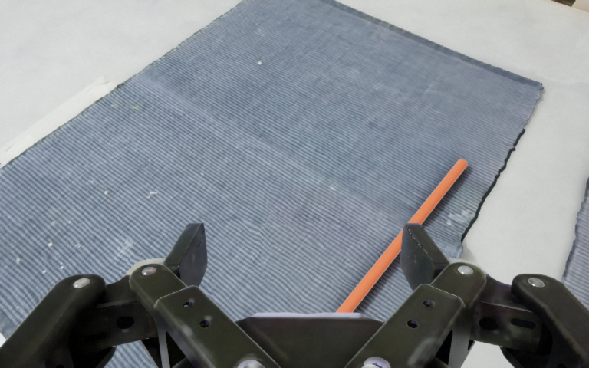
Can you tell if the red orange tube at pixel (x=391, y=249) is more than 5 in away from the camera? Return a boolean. true
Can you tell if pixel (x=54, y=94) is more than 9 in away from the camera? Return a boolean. true
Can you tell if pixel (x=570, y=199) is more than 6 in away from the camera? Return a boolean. true
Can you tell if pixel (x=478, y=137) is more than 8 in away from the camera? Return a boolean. true
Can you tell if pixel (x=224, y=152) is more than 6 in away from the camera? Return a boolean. true
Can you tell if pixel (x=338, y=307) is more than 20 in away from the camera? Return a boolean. false
